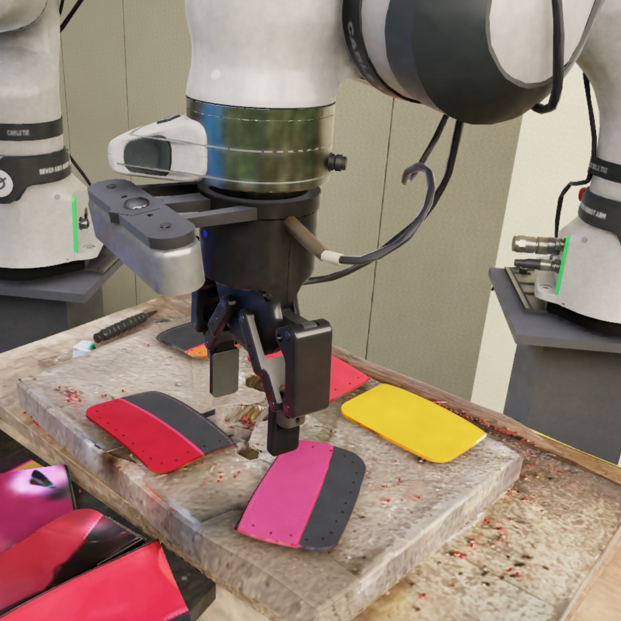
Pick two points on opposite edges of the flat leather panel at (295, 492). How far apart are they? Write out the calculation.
True size ≈ 7.0 cm
Endpoints: (262, 479), (351, 514)
Size in pixels = √((351 − 262)² + (514 − 479)²) = 96 px
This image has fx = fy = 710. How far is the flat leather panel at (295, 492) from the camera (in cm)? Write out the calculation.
Depth = focal length × true size ÷ size in pixels = 710 × 7.0 ÷ 96 = 51.8 cm
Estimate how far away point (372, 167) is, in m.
1.67
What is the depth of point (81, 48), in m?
2.17
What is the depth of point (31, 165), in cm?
86.8
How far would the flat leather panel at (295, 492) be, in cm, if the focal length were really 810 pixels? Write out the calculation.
Depth = focal length × true size ÷ size in pixels = 810 × 7.0 ÷ 96 = 59.1 cm
